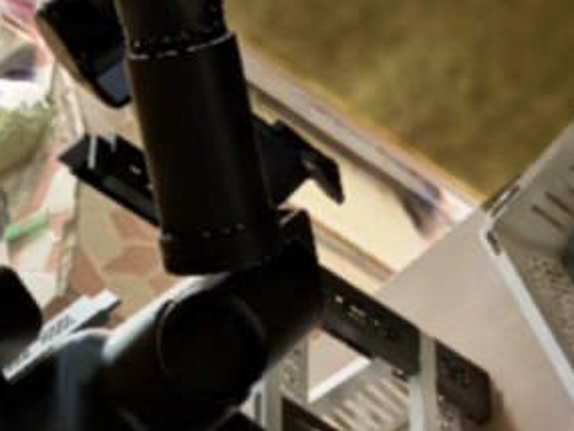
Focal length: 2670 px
Q1. For this image, determine the depth of the spot at column 212, row 115. [m] Number only.
A1. 1.93

Q2. Report the depth value at the spot at column 258, row 123. [m] Number only.
A2. 2.33

Q3. For this image, is the camera closer to the spot at column 464, row 363 or not, when compared with the spot at column 13, row 295? (Y/N)
A3. N.

